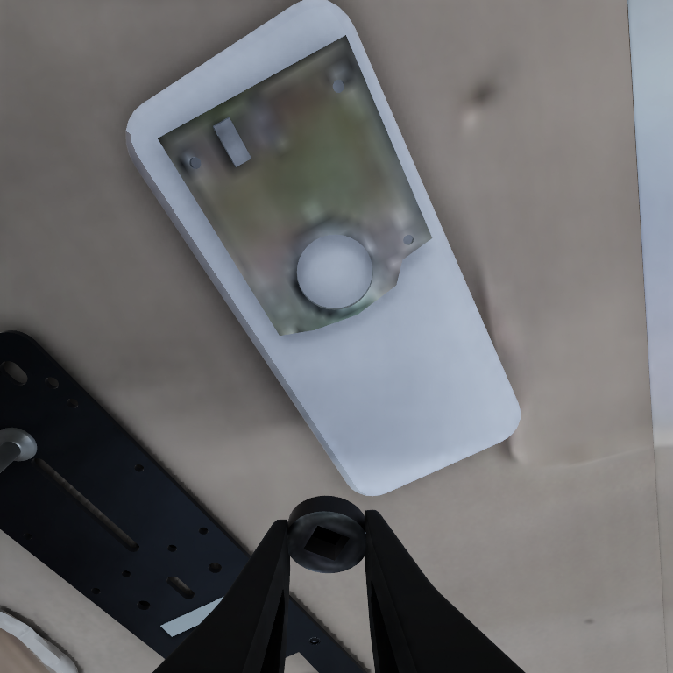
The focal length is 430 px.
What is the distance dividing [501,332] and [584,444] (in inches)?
2.55

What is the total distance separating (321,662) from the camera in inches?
8.34

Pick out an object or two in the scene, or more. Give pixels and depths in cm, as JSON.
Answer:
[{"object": "small round hub", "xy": [339, 546], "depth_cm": 10.5}, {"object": "white wrapped cable", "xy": [17, 628], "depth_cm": 19.6}, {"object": "black metal back plate", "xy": [47, 432], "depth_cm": 15.9}]

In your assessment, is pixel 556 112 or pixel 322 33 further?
pixel 556 112

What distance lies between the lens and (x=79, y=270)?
0.14m

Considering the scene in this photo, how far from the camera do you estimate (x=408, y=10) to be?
119 millimetres

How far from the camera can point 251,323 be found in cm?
12.6

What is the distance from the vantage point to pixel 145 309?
14.8cm

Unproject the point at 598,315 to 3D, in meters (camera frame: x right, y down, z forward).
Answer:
(0.095, -0.007, 0.154)

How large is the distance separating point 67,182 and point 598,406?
0.20m

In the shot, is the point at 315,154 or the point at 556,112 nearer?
the point at 315,154

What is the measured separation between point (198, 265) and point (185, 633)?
0.18 m

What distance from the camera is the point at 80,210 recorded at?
135mm

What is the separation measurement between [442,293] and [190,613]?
18.6 cm

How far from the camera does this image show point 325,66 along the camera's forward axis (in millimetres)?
97

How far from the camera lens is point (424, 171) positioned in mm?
134

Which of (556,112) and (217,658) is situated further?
(556,112)

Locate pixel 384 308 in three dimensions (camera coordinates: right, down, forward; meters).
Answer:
(0.014, -0.008, 0.124)
